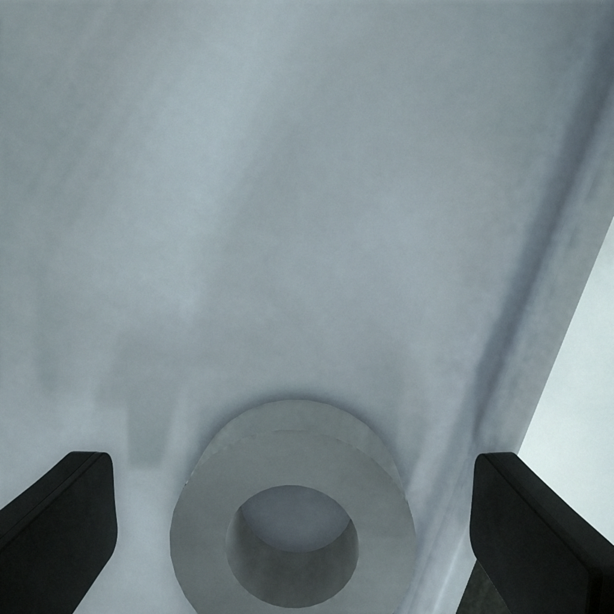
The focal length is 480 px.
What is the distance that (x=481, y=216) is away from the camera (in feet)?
0.340

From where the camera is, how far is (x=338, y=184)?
10.3 cm

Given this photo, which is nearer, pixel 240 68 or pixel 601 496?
pixel 240 68

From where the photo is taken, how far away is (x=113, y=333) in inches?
4.27

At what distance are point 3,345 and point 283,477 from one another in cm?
7.1

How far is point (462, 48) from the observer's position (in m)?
0.099

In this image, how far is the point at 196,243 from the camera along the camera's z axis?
0.105 meters

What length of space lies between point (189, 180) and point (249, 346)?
3.9cm

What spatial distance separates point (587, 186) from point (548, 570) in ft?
0.243

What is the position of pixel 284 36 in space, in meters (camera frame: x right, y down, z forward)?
(-0.005, -0.056, 0.100)

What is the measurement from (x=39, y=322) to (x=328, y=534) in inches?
3.29

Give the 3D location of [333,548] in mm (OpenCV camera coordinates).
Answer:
(6, 54, 107)

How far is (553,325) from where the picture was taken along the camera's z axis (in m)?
0.102

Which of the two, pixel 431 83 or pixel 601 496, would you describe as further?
pixel 601 496

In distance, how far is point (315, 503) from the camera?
0.113 meters

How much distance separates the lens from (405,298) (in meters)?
0.106

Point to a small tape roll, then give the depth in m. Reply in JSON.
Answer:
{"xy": [367, 579], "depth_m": 0.093}
